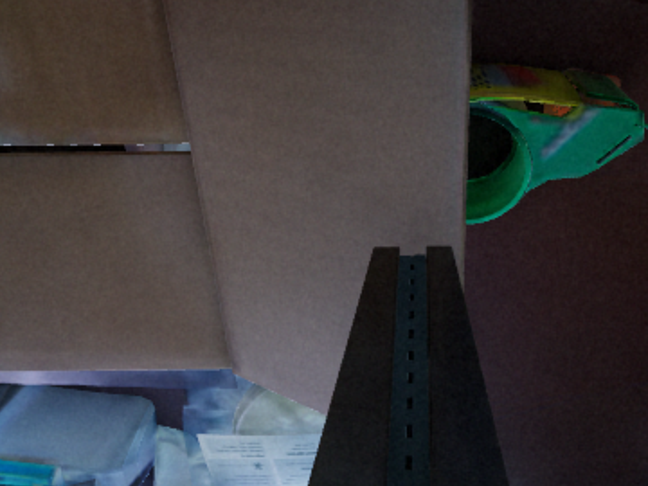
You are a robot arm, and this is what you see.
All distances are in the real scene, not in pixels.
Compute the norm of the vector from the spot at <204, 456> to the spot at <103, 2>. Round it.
43 cm
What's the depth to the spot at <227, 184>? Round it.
17 cm
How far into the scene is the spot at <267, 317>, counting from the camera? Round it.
19 cm
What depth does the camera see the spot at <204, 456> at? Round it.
51 cm
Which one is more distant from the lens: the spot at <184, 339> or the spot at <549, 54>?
the spot at <549, 54>
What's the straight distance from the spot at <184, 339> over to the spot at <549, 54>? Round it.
26 cm
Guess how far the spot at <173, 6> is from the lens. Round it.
15 cm
